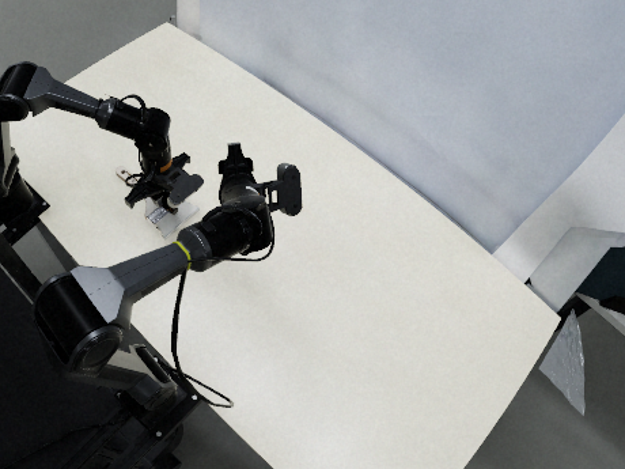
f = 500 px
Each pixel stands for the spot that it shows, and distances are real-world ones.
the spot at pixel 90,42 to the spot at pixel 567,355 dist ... 2.67 m
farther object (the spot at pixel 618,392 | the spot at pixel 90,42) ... The spot at pixel 90,42
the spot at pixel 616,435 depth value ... 1.70 m
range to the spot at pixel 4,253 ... 0.69 m
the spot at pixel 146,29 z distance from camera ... 2.53 m
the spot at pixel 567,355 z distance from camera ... 1.04 m
